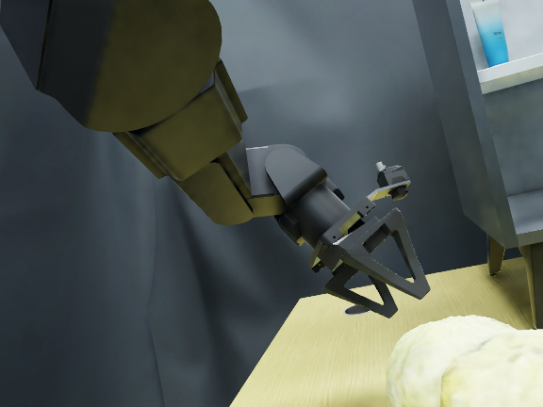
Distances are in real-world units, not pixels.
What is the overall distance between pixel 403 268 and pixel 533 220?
0.58m

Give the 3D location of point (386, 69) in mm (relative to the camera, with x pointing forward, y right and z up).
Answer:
(1153, 271, 315)

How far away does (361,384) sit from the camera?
0.60 metres

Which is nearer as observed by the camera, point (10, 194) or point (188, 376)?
point (10, 194)

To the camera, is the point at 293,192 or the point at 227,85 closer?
the point at 227,85

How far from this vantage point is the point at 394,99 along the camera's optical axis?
114.7 cm

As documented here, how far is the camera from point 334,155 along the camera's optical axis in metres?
1.21

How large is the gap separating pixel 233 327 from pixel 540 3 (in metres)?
0.91

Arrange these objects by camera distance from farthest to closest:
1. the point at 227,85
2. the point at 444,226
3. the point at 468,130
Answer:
the point at 444,226 → the point at 468,130 → the point at 227,85

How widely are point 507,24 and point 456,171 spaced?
0.26 meters

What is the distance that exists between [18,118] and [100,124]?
766 mm

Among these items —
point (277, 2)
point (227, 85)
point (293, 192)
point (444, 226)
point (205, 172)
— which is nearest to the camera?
point (227, 85)

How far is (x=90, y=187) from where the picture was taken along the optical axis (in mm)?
1037

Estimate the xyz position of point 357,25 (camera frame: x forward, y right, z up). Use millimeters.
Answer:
(1195, 210, 432)

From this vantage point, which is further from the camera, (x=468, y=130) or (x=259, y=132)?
(x=259, y=132)

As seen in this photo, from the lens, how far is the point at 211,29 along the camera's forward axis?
27.8cm

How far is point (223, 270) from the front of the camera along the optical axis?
4.004 ft

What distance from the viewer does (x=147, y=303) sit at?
106.3cm

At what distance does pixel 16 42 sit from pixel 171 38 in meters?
0.09

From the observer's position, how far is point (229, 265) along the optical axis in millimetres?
1226

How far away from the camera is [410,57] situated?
3.725 feet

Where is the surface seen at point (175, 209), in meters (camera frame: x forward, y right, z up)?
(1.194, -0.233, -0.015)

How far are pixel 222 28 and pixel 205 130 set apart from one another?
3.411 ft
